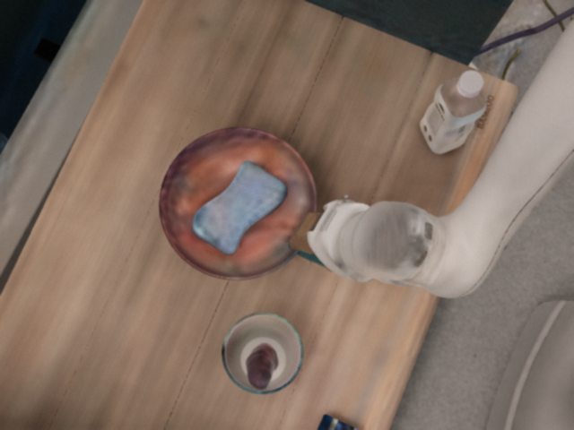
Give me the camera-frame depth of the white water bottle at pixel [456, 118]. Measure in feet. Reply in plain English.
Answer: The distance between the lens and the white water bottle at pixel [456, 118] is 3.9 ft.
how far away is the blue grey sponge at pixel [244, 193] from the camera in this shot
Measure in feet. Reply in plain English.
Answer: From where the picture was taken, the blue grey sponge at pixel [244, 193] is about 3.9 ft away.
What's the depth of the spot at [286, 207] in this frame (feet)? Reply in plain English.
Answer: From where the picture was taken, the spot at [286, 207] is about 4.0 ft away.
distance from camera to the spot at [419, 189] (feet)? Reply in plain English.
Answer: Relative to the camera, the spot at [419, 189] sits at a depth of 4.4 ft.
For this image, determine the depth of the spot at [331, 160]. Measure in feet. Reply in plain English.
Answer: The distance between the lens and the spot at [331, 160] is 4.4 ft.
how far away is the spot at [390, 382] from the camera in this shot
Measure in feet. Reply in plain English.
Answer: Looking through the camera, the spot at [390, 382] is about 4.2 ft away.
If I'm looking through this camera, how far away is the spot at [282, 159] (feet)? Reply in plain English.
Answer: The spot at [282, 159] is at a depth of 4.0 ft.
